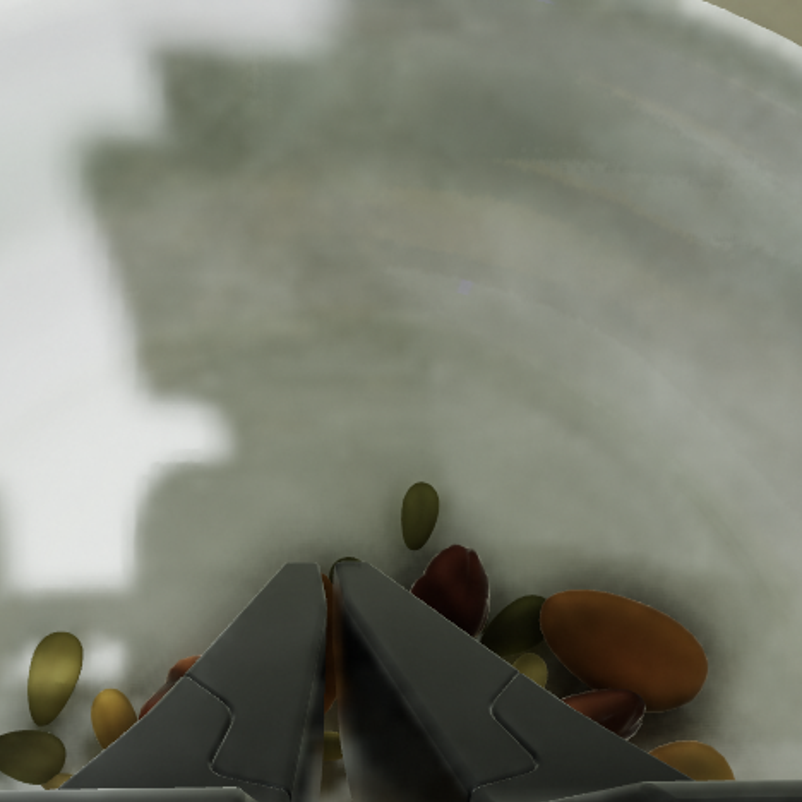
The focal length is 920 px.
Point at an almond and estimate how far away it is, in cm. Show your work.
Position in the image: (650, 636)
Endpoints: (604, 688), (641, 603)
Size in the image = √((641 - 604)² + (688 - 603)²) = 93 px
Real size ≈ 1.2 cm
Distance from the camera = focal length × real size / size in the image = 920 × 1.2 / 93 = 11.9 cm
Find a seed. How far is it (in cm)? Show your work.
Position in the image: (48, 667)
Endpoints: (36, 724), (66, 632)
Size in the image = √((66 - 36)² + (724 - 632)²) = 97 px
Real size ≈ 1.2 cm
Distance from the camera = focal length × real size / size in the image = 920 × 1.2 / 97 = 11.4 cm
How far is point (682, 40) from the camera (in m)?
0.08
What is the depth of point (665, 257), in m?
0.10
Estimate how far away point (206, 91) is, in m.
0.09
